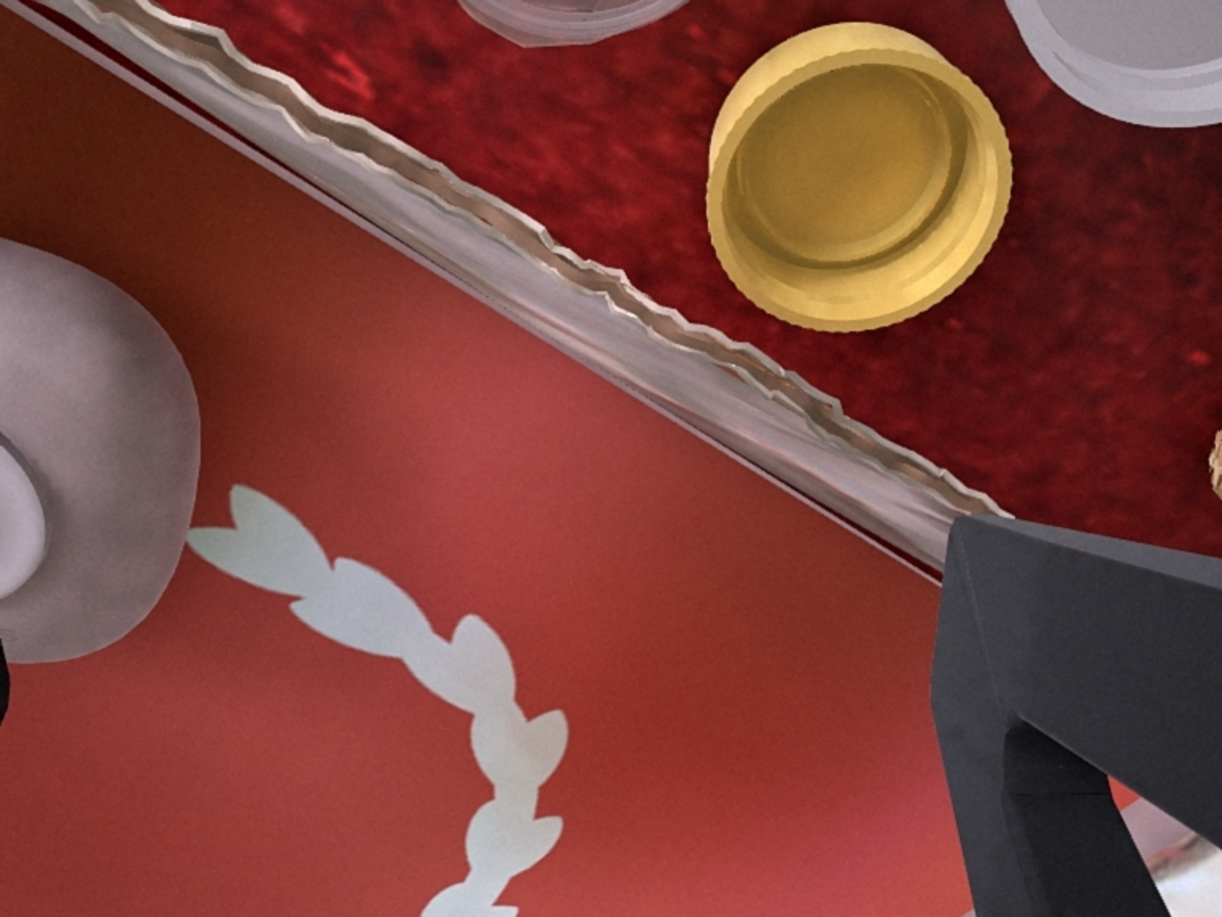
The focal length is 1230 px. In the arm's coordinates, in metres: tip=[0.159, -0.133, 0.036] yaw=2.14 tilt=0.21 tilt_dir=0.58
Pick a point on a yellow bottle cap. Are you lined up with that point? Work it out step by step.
Yellow bottle cap: at (917, 174)
Spot straight below the gripper: (511, 278)
Offset right in the image: about 0.044 m
Offset up in the image: about 0.000 m
Image right, in the arm's axes = (cos(yaw), sin(yaw)) = (cos(2.14), sin(2.14)) = (-0.539, 0.842)
Image up, in the arm's axes = (-sin(yaw), cos(yaw)) = (-0.842, -0.539)
Move = offset right * image right + offset up * image up = 0.044 * (-0.539, 0.842) + 0.000 * (-0.842, -0.539) = (-0.024, 0.037) m
Goal = tip + move = (0.159, -0.133) + (-0.024, 0.037) = (0.135, -0.096) m
Distance to move = sqrt((-0.024)^2 + 0.037^2) = 0.044 m
Lined up (within 0.02 m)? 0.044 >= 0.02, so no
